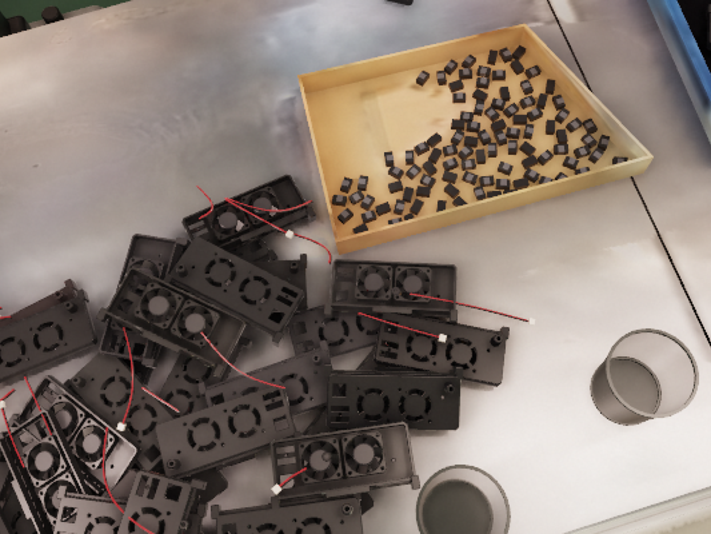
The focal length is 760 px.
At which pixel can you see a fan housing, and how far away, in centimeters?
(422,349), 79.9 centimeters

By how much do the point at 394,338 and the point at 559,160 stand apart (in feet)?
0.977

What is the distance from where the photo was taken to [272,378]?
0.799 metres

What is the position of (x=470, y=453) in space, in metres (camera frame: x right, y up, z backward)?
(0.120, -0.194, -0.789)

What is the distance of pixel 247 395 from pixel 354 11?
1.711ft

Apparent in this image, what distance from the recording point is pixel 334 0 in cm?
99.5

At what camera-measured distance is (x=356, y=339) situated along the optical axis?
823 mm

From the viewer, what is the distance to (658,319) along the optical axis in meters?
0.823

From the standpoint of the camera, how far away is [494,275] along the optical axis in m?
0.853

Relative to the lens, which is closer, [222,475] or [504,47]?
[222,475]

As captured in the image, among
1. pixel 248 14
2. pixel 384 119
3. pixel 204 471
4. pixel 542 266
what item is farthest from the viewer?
pixel 248 14

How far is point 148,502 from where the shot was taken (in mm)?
713

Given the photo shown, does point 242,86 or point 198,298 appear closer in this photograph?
point 198,298

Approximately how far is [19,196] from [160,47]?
0.859 ft

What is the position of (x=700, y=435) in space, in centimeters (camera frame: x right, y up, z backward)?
(35.7, -17.4, -77.9)

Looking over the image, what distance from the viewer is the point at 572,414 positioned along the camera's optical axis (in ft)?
2.609

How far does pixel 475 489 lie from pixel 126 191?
0.534 m

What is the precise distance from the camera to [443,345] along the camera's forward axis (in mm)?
803
